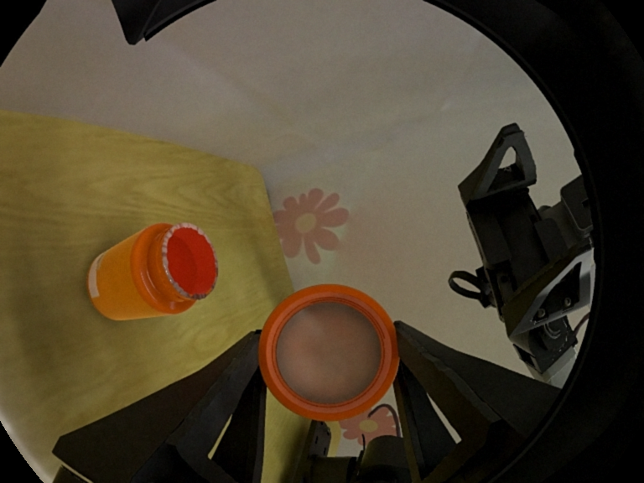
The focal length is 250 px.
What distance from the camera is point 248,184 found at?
0.392m

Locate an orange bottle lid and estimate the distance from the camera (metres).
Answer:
(350, 352), 0.095 metres

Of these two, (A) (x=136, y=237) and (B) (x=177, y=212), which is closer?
(A) (x=136, y=237)

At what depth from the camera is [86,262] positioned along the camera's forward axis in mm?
125

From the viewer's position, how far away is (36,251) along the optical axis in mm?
86

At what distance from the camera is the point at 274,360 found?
0.093 meters

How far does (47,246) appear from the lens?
9.5cm

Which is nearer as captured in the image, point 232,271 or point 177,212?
point 177,212

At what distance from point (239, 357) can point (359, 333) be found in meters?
0.051

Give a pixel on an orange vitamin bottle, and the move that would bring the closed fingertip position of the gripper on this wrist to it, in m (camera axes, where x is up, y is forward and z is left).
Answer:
(137,277), offset (0.022, 0.004, 0.090)

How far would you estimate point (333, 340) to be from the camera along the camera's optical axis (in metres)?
0.098

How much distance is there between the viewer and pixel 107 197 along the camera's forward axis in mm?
152

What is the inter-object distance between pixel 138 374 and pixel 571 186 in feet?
1.203

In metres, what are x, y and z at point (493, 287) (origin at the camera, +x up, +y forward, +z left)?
(-0.035, 0.162, -0.132)

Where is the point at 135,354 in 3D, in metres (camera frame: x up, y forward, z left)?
(-0.086, 0.144, 0.143)

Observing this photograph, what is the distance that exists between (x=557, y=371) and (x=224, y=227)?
1.420 ft

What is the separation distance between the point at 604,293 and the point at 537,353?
0.935ft

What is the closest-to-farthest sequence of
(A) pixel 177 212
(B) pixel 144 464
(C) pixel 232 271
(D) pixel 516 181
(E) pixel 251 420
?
(B) pixel 144 464 → (E) pixel 251 420 → (D) pixel 516 181 → (A) pixel 177 212 → (C) pixel 232 271

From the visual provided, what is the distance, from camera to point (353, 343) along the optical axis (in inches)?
3.81
